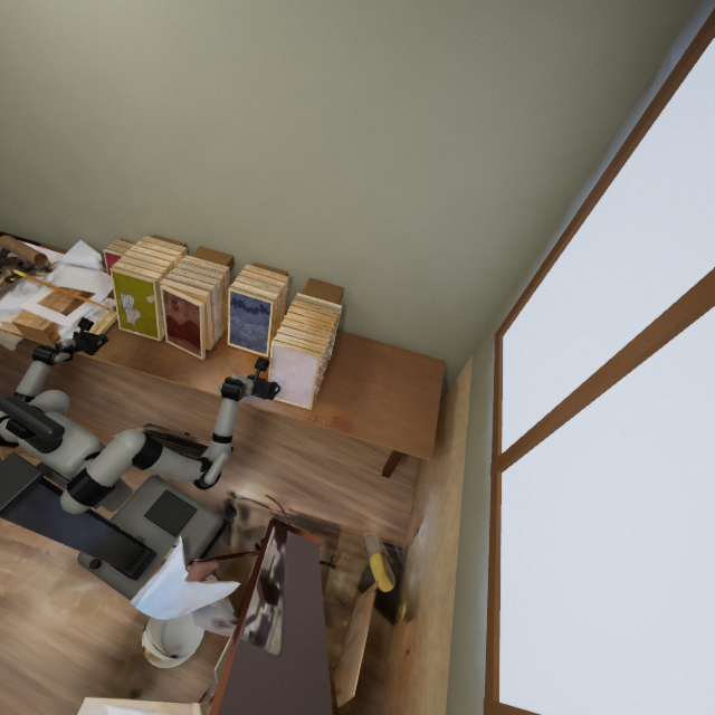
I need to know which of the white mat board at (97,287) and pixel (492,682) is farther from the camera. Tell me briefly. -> Farther: the white mat board at (97,287)
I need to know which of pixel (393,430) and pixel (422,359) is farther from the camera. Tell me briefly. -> Farther: pixel (422,359)
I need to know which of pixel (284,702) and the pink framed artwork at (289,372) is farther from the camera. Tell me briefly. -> Farther: the pink framed artwork at (289,372)
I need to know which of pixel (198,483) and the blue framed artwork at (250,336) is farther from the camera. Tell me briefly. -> Farther: the blue framed artwork at (250,336)
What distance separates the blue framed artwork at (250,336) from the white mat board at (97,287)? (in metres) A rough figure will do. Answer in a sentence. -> My estimate is 0.8m.
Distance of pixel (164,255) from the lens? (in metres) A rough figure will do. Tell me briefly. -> Roughly 1.7m from the viewpoint.
